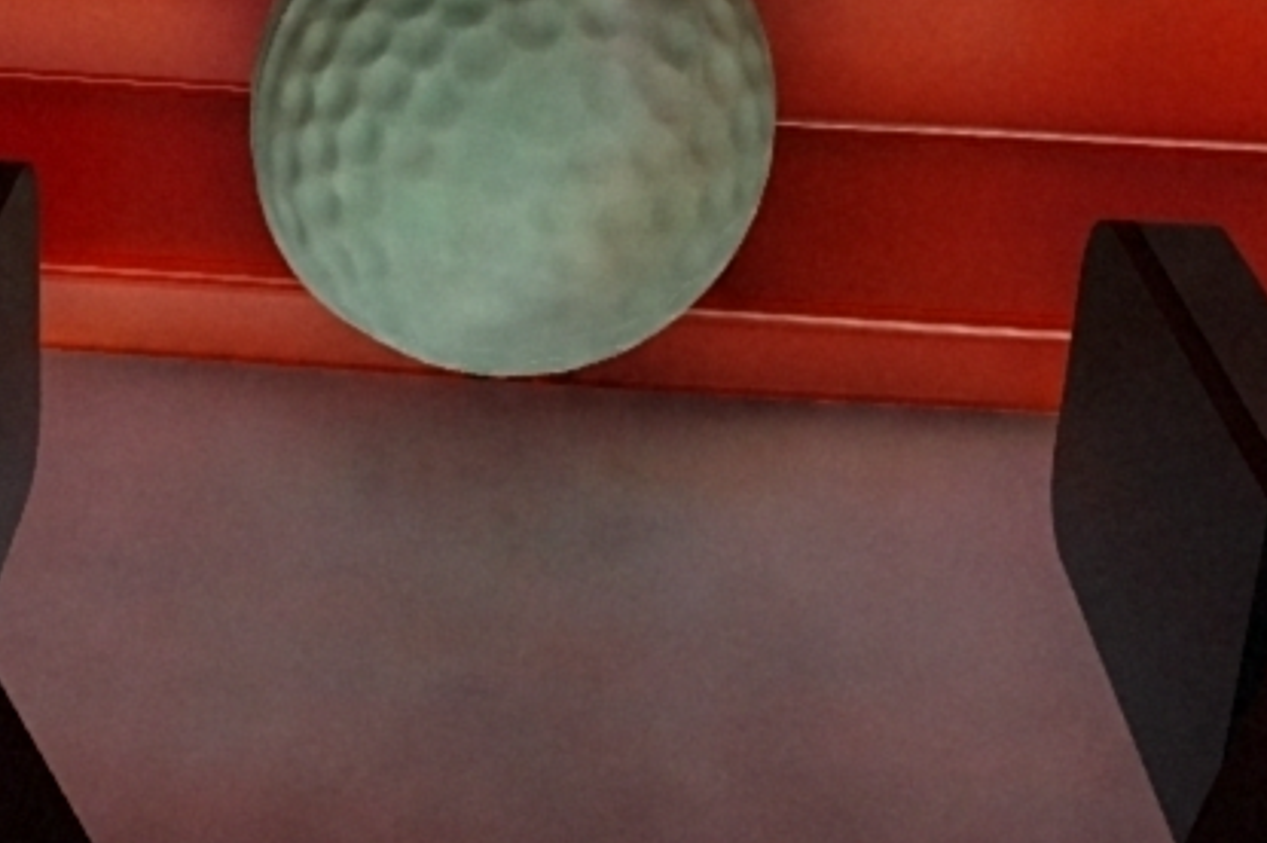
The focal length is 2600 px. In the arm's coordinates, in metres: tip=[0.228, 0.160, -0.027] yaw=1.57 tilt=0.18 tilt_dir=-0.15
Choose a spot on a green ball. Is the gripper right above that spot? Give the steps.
Green ball: pixel (523, 175)
Where the gripper would land: (561, 113)
Offset right in the picture ≈ -0.002 m
Offset up in the picture ≈ -0.004 m
Picture right, in the arm's axes = (cos(yaw), sin(yaw)) = (cos(1.57), sin(1.57)) = (0.001, 1.000)
Picture up, in the arm's axes = (-sin(yaw), cos(yaw)) = (-1.000, 0.001)
Move = offset right · picture right + offset up · picture up = -0.002 · (0.001, 1.000) + (-0.004) · (-1.000, 0.001) = (0.004, -0.002) m
Goal = tip + move = (0.228, 0.160) + (0.004, -0.002) = (0.232, 0.158) m
Length of the move = √(0.004² + (-0.002)²) = 0.004 m
Lined up (within 0.02 m)? 0.004 < 0.02, so yes
